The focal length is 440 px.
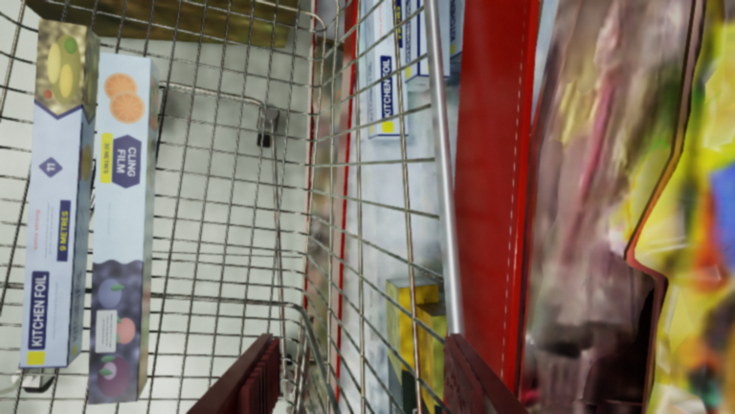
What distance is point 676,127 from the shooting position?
15.4cm

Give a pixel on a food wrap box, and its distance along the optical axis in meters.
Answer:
(121, 256), 0.411 meters

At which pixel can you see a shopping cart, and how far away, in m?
(454, 285), 0.209 m

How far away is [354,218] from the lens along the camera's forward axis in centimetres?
53.5

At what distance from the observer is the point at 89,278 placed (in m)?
0.789

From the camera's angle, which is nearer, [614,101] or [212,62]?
[614,101]

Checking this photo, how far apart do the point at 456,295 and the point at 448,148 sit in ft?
0.247

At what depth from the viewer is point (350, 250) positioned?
0.536m

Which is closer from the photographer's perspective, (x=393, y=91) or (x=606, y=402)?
(x=606, y=402)

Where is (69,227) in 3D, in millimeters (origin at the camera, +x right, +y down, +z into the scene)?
(-274, 19, 402)

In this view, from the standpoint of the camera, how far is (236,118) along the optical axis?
84.5 cm

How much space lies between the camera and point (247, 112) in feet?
2.787

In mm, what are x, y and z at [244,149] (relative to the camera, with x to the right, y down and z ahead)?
(-240, -111, 851)

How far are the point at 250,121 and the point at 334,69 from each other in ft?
1.509

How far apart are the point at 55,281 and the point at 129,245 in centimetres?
7.0

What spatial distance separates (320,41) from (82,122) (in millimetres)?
464

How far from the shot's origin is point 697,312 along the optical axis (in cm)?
15.4

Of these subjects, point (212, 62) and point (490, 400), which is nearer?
point (490, 400)

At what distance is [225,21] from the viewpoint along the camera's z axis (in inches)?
28.23
